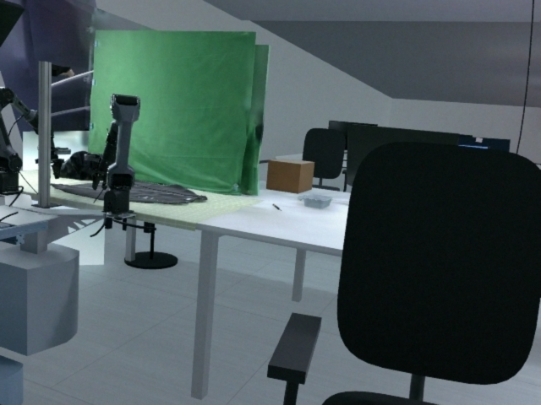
- range to the light gray food box at (322, 202): 2.25 meters
- lens-to-dark gray cloth at (136, 192) distance: 2.23 meters
- camera range to the carton at (278, 171): 2.73 meters
